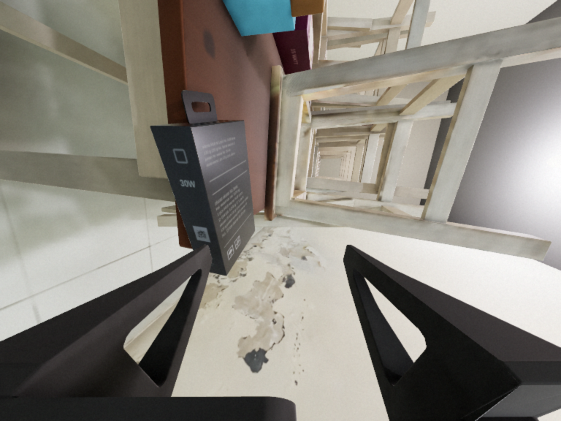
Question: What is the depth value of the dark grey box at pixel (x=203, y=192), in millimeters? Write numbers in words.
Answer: One hundred forty-eight millimetres.

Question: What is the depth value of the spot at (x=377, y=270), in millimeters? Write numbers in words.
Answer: Seventy-seven millimetres.

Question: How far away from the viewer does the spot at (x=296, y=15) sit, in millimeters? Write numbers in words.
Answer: One hundred ninety-seven millimetres.

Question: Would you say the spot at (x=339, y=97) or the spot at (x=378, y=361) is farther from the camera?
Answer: The spot at (x=339, y=97).

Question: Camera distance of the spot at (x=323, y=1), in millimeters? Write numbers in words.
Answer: One hundred eighty-three millimetres.

